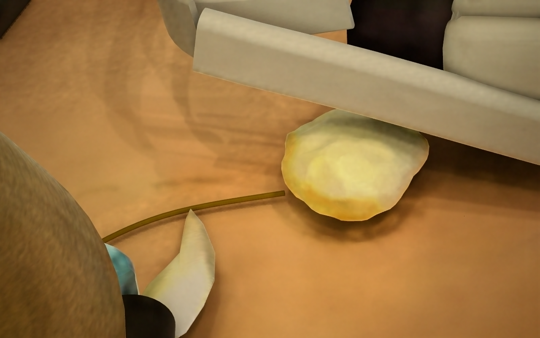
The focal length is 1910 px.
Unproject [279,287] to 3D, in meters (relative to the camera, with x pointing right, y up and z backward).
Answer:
(0.003, -0.039, -0.630)

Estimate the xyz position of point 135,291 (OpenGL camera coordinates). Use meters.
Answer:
(-0.041, -0.037, -0.583)

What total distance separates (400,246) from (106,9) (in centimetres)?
20.2

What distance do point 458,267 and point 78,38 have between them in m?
0.22

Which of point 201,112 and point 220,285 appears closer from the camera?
point 220,285

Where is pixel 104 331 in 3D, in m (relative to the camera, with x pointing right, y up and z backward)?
(-0.042, -0.042, -0.490)

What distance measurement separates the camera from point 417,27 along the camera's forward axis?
0.61m

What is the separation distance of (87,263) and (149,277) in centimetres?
17.5

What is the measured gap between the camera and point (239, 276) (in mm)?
638

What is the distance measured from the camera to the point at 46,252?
0.45 meters

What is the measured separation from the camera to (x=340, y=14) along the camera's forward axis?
0.61m

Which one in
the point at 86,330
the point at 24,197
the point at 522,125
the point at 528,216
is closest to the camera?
the point at 24,197

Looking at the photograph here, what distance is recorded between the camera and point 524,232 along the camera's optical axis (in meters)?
0.63

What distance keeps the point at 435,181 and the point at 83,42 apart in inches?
7.00

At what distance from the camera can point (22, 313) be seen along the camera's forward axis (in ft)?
1.48

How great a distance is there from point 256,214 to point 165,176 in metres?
0.04

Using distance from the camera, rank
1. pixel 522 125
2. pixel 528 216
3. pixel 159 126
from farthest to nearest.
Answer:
pixel 159 126, pixel 528 216, pixel 522 125

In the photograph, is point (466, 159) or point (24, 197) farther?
point (466, 159)

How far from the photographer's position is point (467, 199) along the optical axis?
2.116ft

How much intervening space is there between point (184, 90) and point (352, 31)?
0.12 m

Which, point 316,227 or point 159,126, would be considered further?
point 159,126

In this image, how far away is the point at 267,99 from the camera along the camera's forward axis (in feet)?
2.33

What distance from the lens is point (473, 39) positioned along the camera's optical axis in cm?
59.0
